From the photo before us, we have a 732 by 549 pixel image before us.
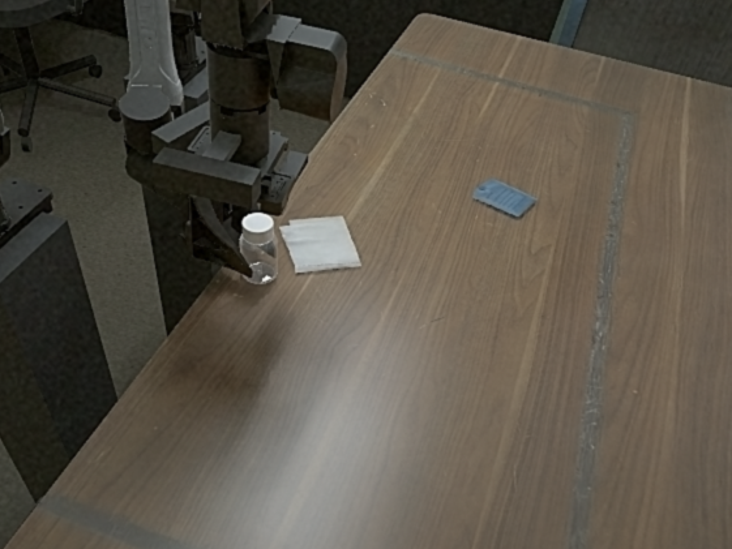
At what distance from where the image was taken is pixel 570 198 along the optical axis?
1.043 m

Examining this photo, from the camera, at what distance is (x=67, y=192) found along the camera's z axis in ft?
7.597

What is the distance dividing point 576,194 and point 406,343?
43.2 centimetres

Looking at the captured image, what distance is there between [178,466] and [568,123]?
2.984ft

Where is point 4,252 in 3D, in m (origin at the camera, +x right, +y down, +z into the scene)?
(-0.453, -0.025, 0.825)

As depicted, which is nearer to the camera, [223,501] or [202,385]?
[223,501]

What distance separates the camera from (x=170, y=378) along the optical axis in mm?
706

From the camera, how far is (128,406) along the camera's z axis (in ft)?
2.211

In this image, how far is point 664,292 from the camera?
90.4cm

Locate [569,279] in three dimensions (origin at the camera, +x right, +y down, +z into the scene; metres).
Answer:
(0.270, 0.011, 0.902)

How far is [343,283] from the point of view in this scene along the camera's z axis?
84.8 cm

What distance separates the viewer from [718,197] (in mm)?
1089

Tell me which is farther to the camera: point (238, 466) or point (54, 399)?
point (54, 399)

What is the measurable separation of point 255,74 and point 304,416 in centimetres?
33.6

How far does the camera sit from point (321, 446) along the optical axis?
0.664 meters

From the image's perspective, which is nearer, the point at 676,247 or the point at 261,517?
the point at 261,517

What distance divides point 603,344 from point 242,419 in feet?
1.465
